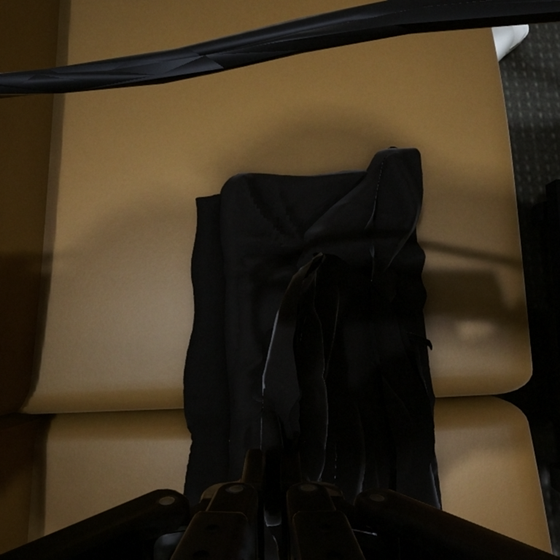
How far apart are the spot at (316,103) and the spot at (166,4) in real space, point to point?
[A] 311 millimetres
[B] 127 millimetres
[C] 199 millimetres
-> C
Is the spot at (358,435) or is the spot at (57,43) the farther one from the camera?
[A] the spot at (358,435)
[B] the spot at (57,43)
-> B
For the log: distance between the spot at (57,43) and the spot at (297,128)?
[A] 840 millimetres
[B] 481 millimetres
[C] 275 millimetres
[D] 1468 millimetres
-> C
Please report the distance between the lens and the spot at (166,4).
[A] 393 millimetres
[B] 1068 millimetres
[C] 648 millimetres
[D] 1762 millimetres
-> A
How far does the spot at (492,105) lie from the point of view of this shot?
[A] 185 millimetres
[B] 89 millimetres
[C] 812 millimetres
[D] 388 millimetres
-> D
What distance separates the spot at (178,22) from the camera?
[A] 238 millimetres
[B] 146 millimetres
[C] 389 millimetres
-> C
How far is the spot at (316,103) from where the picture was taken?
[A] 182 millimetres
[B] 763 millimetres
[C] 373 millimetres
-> C
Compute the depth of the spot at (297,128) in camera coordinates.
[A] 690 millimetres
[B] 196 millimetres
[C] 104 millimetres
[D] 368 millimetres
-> D
